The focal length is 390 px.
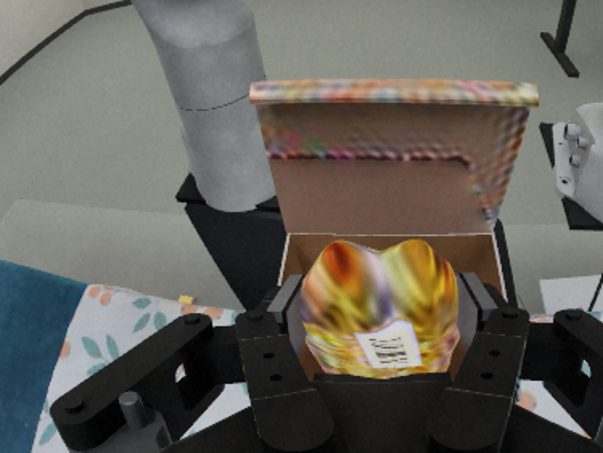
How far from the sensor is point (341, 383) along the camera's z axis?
0.081 m

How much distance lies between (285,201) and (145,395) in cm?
10.7

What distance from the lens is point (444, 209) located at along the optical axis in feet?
0.523

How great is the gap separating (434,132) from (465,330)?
0.072m

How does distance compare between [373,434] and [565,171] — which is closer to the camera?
[373,434]

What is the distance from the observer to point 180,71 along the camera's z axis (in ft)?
1.137

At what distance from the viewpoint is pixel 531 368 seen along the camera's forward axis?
0.302 feet

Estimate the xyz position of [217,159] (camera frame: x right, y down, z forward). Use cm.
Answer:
(-9.6, -7.3, 42.9)

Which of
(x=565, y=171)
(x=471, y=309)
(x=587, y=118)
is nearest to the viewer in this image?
(x=471, y=309)

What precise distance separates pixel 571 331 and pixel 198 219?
0.480 metres

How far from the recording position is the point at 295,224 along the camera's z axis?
18.3 centimetres

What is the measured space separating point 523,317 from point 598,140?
0.372 meters

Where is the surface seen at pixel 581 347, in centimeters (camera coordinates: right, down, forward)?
(6.8, 3.4, 7.6)

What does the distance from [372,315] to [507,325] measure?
0.152 feet

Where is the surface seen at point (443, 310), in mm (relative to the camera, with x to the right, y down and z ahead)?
(49, 31, 129)

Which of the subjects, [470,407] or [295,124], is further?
[295,124]

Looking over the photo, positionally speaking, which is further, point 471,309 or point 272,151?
point 272,151

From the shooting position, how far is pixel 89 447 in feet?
0.212

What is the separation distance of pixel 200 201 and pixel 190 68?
0.195 meters

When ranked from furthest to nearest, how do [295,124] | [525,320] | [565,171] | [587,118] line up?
[565,171] → [587,118] → [295,124] → [525,320]

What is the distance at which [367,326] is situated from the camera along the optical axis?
0.419 ft

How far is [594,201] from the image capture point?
1.172 ft

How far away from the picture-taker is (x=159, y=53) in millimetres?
345
